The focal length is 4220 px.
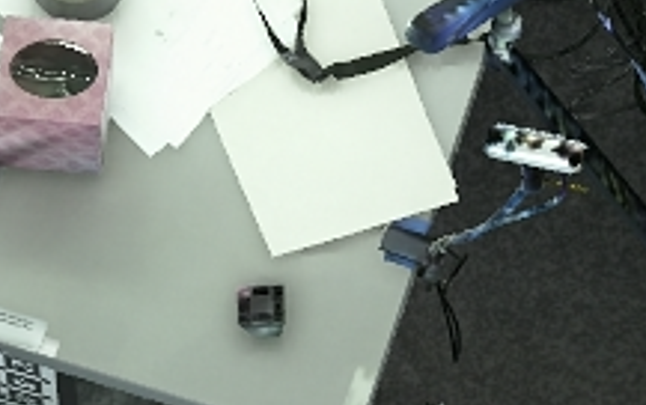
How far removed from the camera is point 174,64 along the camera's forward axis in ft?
14.58

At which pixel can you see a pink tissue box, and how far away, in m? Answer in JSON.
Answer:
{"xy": [69, 108], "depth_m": 4.282}

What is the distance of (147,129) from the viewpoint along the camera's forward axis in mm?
4414

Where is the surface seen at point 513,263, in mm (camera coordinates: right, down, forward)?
(233, 75, 5168)

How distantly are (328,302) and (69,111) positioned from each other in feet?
1.09

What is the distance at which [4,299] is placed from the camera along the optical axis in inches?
170.79

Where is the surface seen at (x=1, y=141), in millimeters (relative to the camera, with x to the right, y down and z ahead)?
(-330, -63, 4334)

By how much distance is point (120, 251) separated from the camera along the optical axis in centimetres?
436.1

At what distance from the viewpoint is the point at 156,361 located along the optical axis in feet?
14.15

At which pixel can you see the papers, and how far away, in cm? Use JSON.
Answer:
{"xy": [320, 147], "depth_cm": 440.9}

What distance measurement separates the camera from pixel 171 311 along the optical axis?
14.227 ft

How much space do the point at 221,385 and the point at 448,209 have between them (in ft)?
3.09

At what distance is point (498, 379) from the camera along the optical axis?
5108 mm

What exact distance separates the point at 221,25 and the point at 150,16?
0.08 meters

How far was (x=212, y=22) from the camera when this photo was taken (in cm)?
446.3
